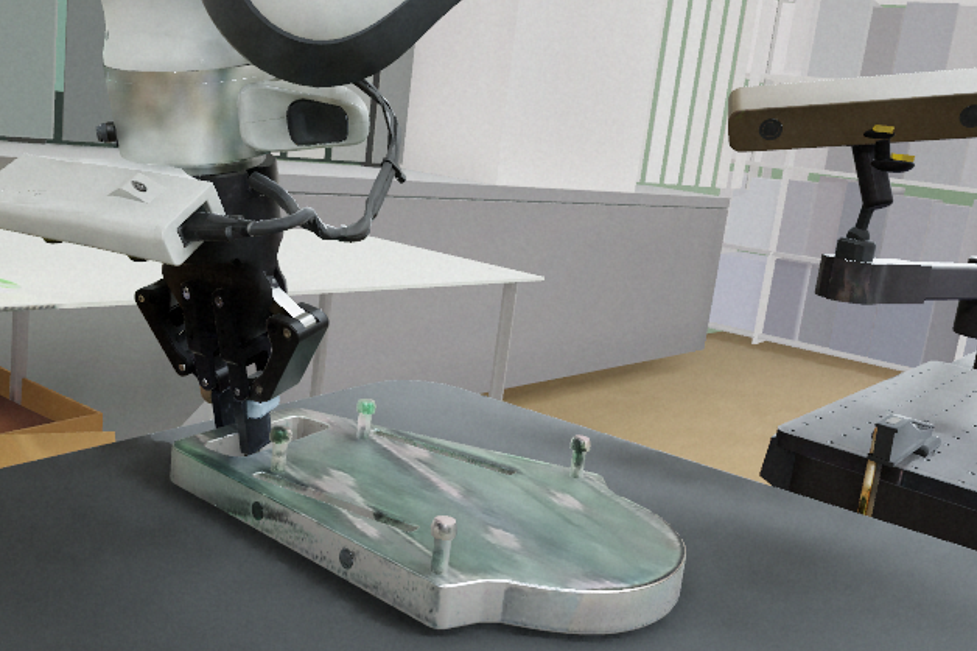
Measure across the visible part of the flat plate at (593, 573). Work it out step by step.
Real span ≈ 27.7 cm
Opposite edges: (169, 473), (684, 563)
Apparent span = √((684 − 169)² + (563 − 473)²) = 523 px
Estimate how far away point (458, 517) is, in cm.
47.2
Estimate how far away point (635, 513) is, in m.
0.508
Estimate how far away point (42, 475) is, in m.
0.517
